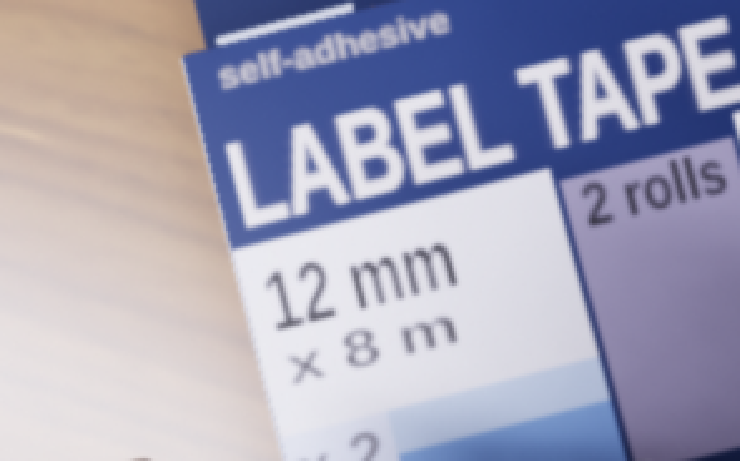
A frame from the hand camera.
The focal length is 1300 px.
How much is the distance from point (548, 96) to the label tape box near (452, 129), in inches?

About 0.5 inches.

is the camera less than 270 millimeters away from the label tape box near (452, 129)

yes

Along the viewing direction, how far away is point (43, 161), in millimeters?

About 218 millimeters.

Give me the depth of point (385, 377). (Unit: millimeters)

Around 176 millimeters.

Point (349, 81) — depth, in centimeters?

Roughly 18.0 centimeters from the viewpoint.

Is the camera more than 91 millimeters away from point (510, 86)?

yes

